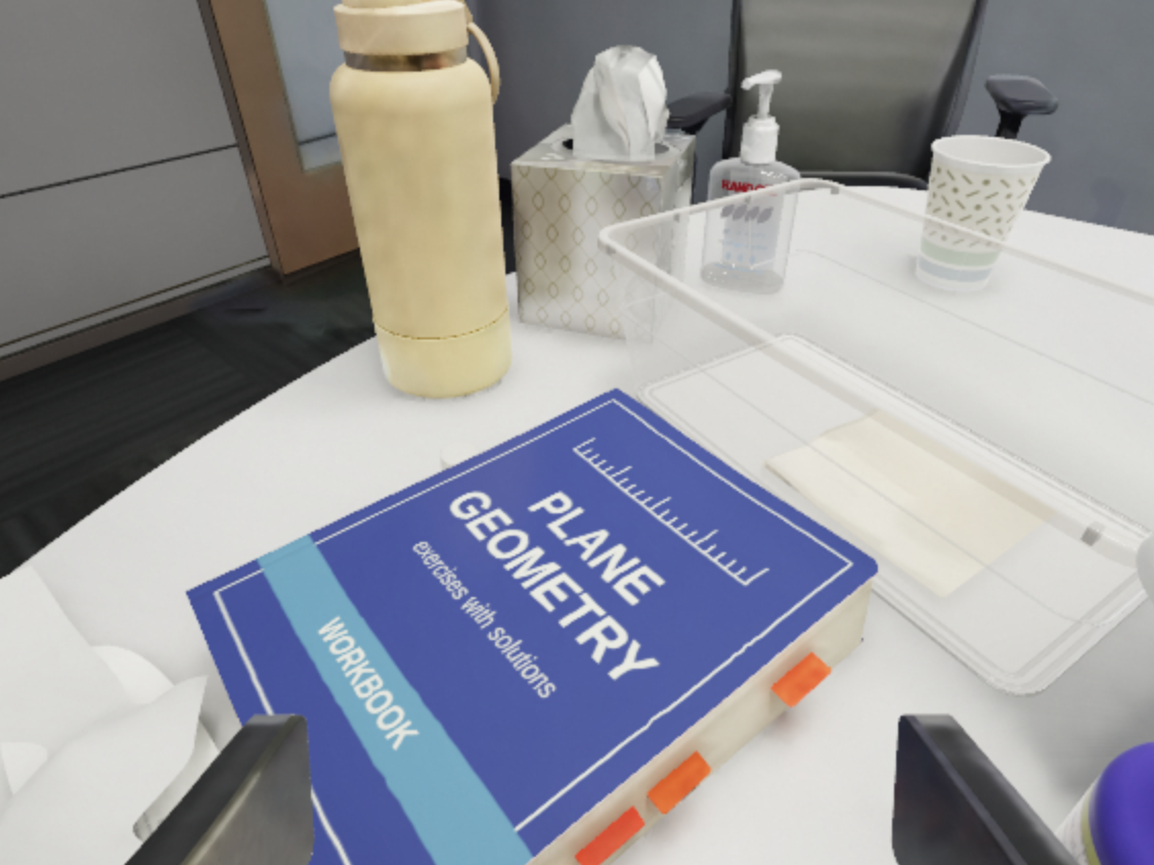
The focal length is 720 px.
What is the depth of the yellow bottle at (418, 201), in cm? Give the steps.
Physical size ~ 20.8 cm
Opposite edges: (407, 55), (435, 398)
Size in pixels = sqrt((435 - 407)**2 + (398 - 55)**2) = 344 px
Depth = focal length * physical size / size in pixels = 720 * 20.8 / 344 = 43.5 cm
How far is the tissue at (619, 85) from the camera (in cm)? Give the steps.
Physical size ~ 8.5 cm
Opposite edges: (619, 44), (619, 154)
Size in pixels = 154 - 44 = 110 px
Depth = focal length * physical size / size in pixels = 720 * 8.5 / 110 = 55.6 cm
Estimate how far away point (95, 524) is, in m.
0.395
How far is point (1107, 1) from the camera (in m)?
1.439
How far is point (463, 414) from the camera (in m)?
0.480
